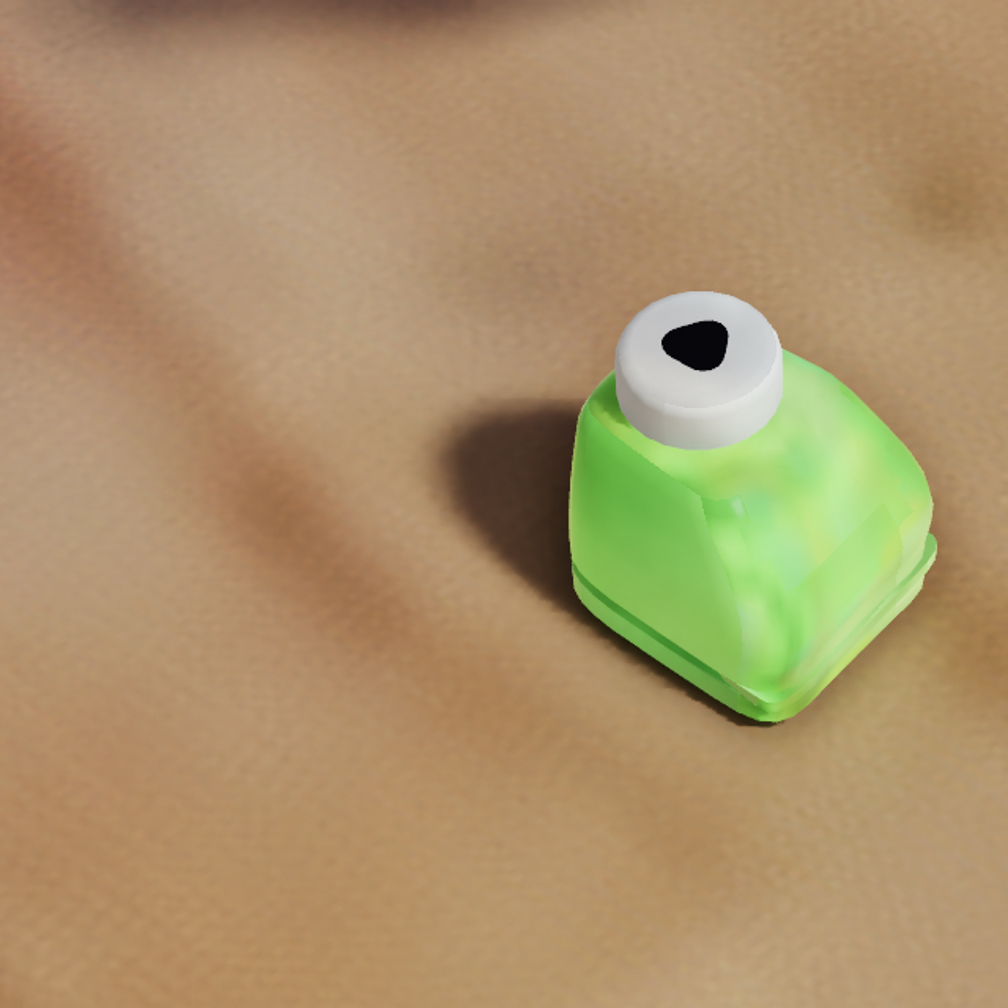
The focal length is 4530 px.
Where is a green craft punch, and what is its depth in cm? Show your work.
Pixel: (752, 514)
Opposite edges: (592, 391), (877, 634)
Size in pixels = √((877 - 592)² + (634 - 391)²) = 375 px
Actual size ≈ 3.7 cm
Distance from the camera = focal length · actual size / size in pixels = 4530 · 3.7 / 375 = 44.7 cm
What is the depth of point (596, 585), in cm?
43.6
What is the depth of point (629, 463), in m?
0.422
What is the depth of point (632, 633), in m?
0.436
